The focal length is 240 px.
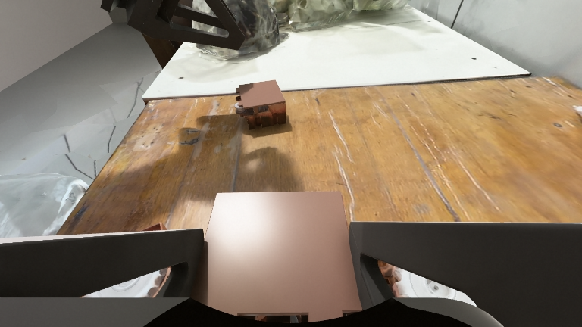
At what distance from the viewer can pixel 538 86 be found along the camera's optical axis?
337mm

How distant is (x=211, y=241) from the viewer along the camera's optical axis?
93 millimetres

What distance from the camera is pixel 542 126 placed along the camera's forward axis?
0.900ft

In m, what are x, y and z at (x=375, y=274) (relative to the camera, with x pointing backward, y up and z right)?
(-0.075, -0.035, 0.026)

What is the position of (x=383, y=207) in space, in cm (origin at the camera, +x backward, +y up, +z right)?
(-20.3, -3.8, 7.8)

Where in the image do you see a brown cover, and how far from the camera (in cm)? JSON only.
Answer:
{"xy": [286, 267], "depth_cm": 8.5}

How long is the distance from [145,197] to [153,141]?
0.086 m

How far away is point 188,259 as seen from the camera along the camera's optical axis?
7.8 centimetres

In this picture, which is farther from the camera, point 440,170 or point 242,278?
point 440,170

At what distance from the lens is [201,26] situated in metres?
0.428

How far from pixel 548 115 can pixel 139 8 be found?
1.442 ft

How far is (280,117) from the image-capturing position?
0.940ft

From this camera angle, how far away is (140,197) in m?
0.220

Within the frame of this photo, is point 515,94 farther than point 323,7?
No

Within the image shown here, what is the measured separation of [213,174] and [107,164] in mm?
118

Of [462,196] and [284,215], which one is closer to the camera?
[284,215]

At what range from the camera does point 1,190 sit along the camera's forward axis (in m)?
0.603

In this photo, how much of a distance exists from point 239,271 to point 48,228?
2.449ft
